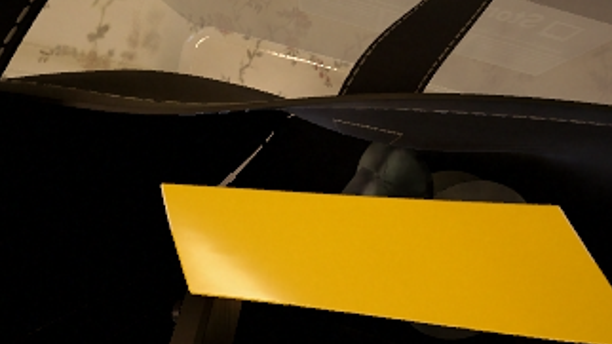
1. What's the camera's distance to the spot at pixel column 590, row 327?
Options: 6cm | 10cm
6cm
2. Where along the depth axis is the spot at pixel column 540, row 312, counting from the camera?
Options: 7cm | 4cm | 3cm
7cm
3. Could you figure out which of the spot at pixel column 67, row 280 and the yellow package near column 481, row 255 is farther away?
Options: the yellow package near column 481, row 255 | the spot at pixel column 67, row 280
the spot at pixel column 67, row 280
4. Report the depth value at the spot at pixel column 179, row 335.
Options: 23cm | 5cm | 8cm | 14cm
8cm
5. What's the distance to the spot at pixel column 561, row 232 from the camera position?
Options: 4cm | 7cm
7cm
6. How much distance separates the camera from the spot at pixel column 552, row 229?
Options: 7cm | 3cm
7cm
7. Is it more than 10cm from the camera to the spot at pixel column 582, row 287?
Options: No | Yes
No
